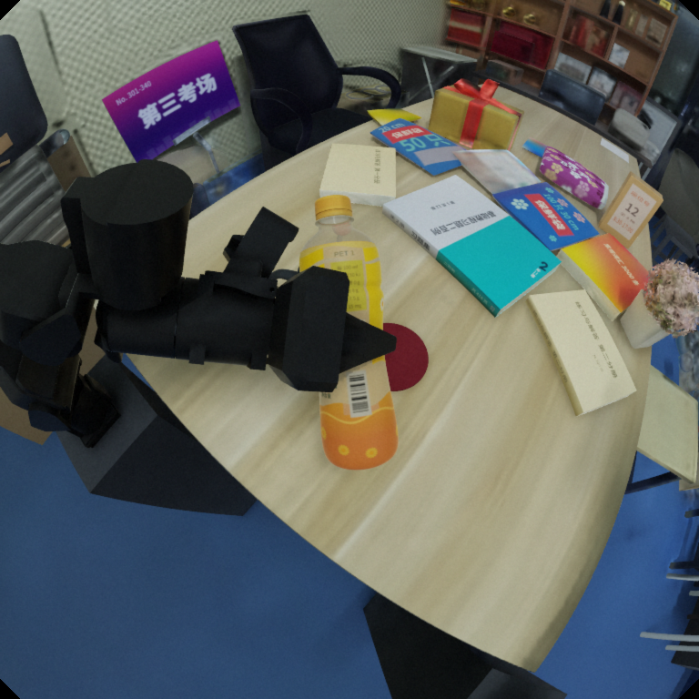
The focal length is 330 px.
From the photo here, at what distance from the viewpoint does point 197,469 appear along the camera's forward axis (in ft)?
1.639

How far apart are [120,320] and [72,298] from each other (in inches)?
1.48

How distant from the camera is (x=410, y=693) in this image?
270 millimetres

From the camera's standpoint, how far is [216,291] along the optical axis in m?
0.199

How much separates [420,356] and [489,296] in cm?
13.5

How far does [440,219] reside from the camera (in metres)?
0.491

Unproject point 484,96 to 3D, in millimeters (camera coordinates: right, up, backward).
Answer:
(330, 618, -593)

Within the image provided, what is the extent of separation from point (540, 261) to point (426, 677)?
645 mm

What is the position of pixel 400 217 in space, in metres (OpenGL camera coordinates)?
(0.079, 0.207, -0.489)

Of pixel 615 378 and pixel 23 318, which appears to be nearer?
pixel 23 318

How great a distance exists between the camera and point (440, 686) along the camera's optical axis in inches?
9.56

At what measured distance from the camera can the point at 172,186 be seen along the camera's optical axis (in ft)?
0.425

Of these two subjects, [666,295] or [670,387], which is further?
[670,387]

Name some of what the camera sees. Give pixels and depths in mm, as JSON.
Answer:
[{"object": "gift box", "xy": [467, 126], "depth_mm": 645}, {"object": "teal white book", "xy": [491, 239], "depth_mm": 475}, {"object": "potted pink flowers", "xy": [678, 298], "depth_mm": 293}, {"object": "cream book", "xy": [580, 323], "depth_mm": 407}]

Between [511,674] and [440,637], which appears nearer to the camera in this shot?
[511,674]

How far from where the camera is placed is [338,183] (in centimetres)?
52.6

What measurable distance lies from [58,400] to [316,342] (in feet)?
0.871

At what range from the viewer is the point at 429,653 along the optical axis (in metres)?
0.335
